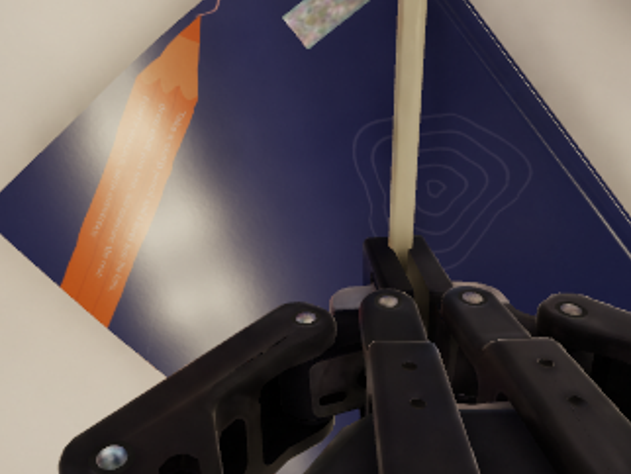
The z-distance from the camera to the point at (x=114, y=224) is 0.214 m.
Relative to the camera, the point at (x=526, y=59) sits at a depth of 0.241 m.
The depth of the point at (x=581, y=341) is 0.114 m.
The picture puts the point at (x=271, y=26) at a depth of 0.192 m.
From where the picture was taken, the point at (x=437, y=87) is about 0.200 m away.
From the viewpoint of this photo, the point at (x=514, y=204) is 0.218 m away.
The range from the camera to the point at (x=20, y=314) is 0.275 m.
